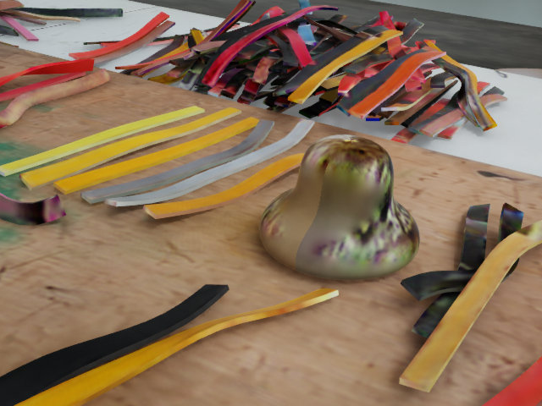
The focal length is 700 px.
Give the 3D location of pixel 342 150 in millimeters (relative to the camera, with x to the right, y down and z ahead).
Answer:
(27, -20, 262)

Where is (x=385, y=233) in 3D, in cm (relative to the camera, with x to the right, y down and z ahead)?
(4.3, 1.1, 26.2)

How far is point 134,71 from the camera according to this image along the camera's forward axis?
1.648 ft

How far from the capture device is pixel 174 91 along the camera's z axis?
1.515 feet

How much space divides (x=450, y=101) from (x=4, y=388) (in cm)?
37.7

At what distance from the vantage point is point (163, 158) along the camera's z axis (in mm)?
352

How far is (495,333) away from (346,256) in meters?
0.057

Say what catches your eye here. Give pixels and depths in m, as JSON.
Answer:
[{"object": "yellow strip", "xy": [71, 167], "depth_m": 0.331}, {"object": "black strip", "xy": [30, 379], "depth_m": 0.193}, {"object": "pale grey strip", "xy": [290, 137], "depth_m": 0.388}, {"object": "mottled bell-shaped ornament", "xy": [316, 222], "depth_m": 0.261}]

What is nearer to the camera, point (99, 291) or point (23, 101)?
point (99, 291)

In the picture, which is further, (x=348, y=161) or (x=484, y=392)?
(x=348, y=161)

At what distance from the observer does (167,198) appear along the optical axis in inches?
12.25

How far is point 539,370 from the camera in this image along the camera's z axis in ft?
0.694

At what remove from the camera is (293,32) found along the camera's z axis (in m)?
0.492

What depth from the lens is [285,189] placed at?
33.2 cm

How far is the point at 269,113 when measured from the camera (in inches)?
17.09

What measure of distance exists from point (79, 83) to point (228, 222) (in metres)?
0.197

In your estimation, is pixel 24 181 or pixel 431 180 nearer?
pixel 24 181

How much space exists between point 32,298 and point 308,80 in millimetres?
229
